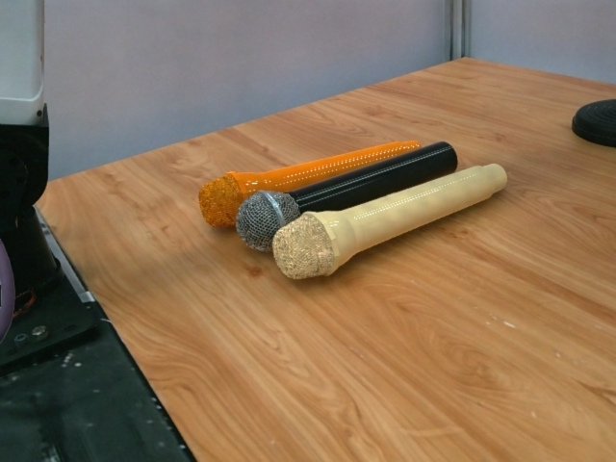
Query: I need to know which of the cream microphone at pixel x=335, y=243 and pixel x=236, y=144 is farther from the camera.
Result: Pixel x=236, y=144
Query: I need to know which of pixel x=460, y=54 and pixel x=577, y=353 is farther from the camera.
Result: Pixel x=460, y=54
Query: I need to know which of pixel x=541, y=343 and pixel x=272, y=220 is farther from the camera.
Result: Pixel x=272, y=220
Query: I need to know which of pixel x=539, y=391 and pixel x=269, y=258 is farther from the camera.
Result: Pixel x=269, y=258
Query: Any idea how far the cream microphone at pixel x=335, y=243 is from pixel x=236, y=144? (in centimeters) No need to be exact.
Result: 35 cm
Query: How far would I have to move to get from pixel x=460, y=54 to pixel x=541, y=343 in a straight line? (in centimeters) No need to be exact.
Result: 77 cm
